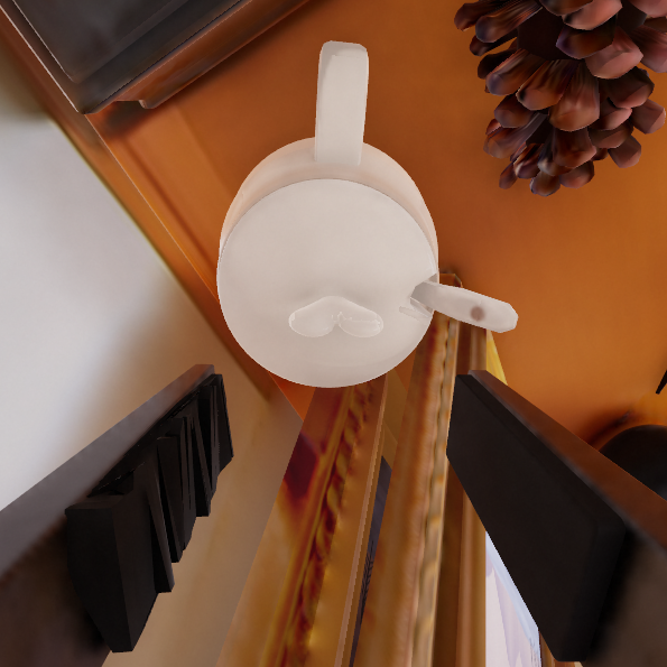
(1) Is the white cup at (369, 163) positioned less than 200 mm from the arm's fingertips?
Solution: yep
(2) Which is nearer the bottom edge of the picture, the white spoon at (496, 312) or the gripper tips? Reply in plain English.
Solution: The gripper tips are nearer the bottom of the picture than the white spoon at (496, 312).
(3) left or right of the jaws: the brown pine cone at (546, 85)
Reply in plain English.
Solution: Compared with the jaws, the brown pine cone at (546, 85) is off to the right.
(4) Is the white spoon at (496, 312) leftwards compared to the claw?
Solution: nope
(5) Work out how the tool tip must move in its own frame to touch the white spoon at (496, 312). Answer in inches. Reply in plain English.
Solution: Using the gripper's own axes, the move from the fingertips to the white spoon at (496, 312) is 1.8 in right, 0.6 in up and 1.5 in forward.
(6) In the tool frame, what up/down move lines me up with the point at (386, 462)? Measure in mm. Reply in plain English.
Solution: In the tool frame, the vertical correction needed to align with the point at (386, 462) is 81 mm down.
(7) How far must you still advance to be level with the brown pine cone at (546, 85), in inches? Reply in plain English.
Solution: The along-axis distance from the fingertips to the brown pine cone at (546, 85) works out to 2.5 in.
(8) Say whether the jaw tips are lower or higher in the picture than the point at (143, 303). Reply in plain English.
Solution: In the picture, the jaw tips appear lower than the point at (143, 303).
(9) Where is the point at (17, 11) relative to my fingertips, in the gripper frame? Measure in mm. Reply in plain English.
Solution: In the end effector's frame, the offset from the fingertips to the point at (17, 11) is 86 mm left, 93 mm up and 56 mm forward.
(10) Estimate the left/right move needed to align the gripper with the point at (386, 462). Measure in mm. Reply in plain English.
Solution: The arm's lateral step to align the jaws with the point at (386, 462) is 28 mm right.
